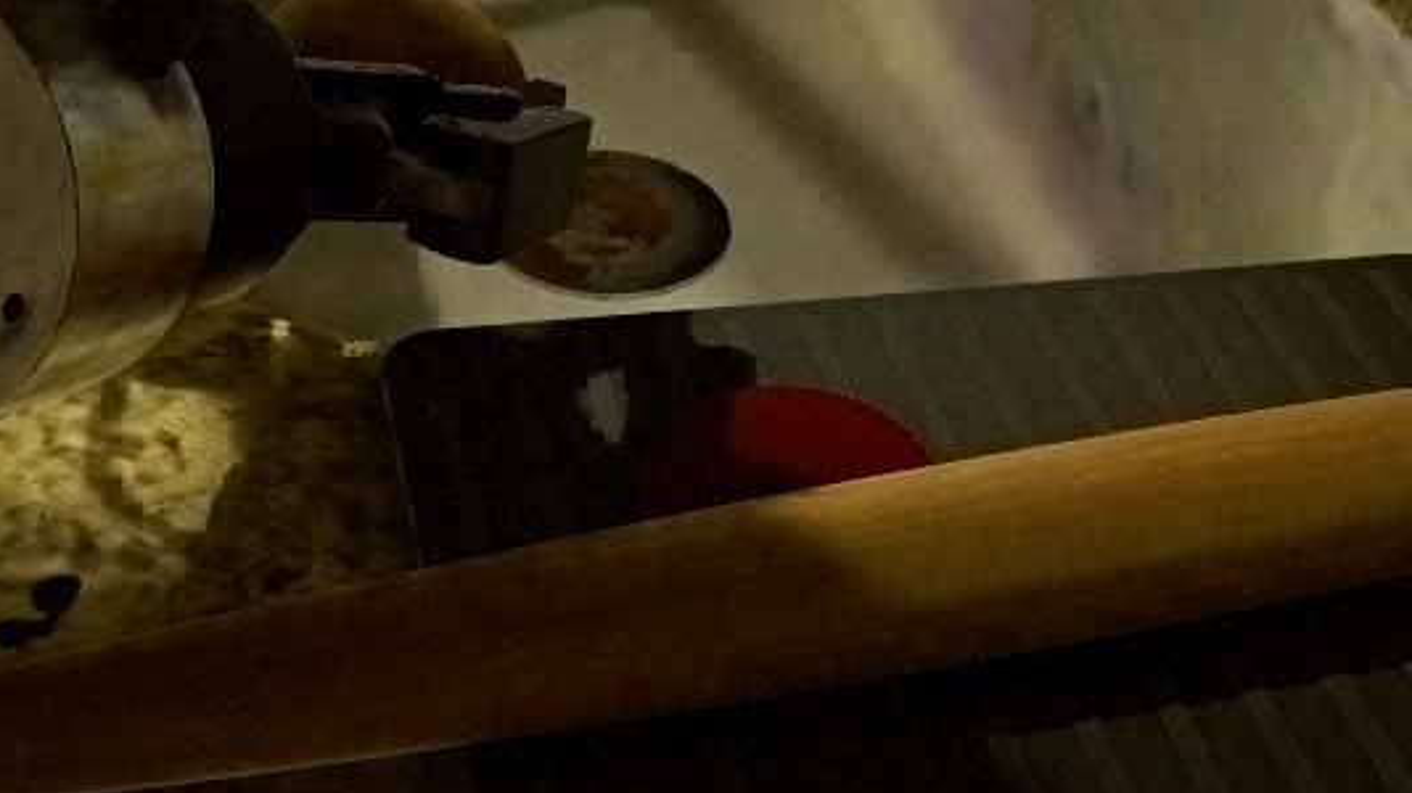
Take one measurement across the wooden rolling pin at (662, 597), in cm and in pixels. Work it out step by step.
True span ≈ 3.8 cm
Endpoints: (648, 520), (683, 710)
Apparent span = √((683 − 648)² + (710 − 520)²) = 193 px
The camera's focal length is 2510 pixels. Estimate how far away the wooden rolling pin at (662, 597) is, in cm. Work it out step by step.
Depth = focal length × true span / apparent span = 2510 × 3.8 / 193 = 49.4 cm
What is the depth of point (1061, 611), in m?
0.504
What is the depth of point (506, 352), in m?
0.604
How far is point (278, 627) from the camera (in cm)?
47.5
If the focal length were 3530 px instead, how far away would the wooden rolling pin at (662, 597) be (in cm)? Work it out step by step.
Depth = focal length × true span / apparent span = 3530 × 3.8 / 193 = 69.5 cm
